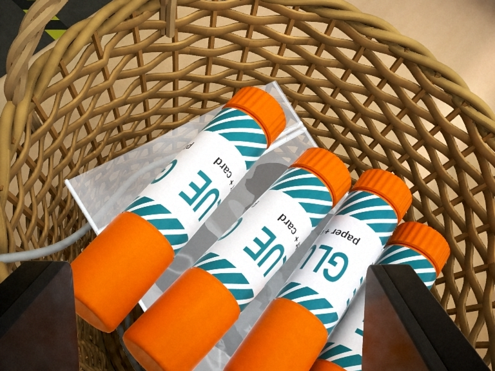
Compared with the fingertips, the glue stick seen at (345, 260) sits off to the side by thirty-four millimetres right.
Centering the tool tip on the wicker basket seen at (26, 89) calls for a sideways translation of fifty-six millimetres left.
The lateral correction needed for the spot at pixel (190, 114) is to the left.
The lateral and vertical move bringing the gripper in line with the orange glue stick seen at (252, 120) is six millimetres right and twenty-four millimetres up.
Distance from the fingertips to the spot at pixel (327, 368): seventy-two millimetres.
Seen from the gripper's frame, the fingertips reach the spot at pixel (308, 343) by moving twenty-one millimetres right, thirty-three millimetres down and fifty millimetres forward.
